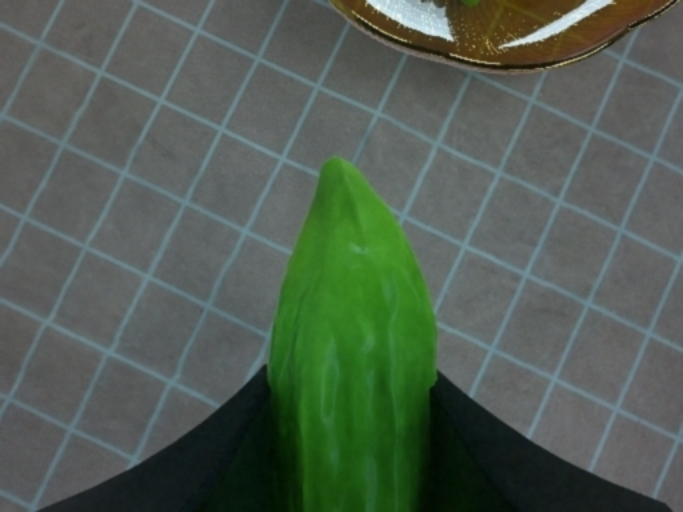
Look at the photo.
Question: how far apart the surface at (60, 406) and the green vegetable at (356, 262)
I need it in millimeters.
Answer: 215 millimeters

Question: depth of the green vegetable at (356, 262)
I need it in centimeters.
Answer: 8.8 centimeters

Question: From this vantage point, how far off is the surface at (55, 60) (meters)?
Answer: 0.213 meters

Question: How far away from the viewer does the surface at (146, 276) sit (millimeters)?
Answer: 209 millimeters

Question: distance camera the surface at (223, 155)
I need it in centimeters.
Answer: 21.2 centimeters

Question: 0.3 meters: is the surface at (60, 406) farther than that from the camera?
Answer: No

